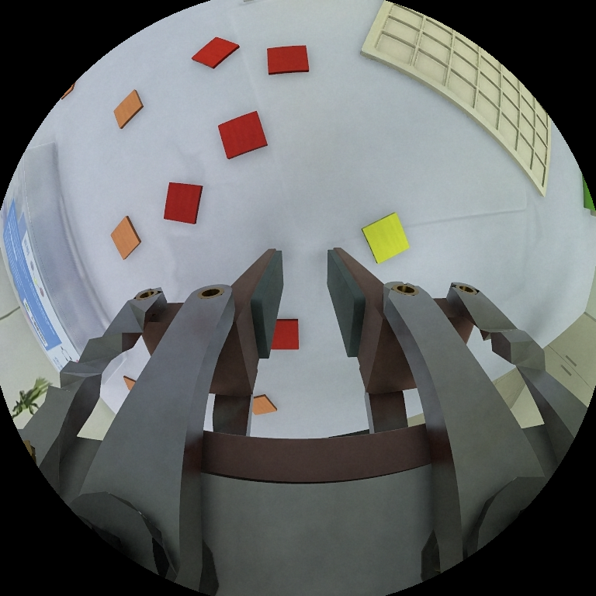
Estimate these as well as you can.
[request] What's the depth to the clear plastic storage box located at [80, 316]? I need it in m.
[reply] about 0.123 metres
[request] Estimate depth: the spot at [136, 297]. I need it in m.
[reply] about 0.042 metres
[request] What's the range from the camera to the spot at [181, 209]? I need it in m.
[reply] about 0.118 metres
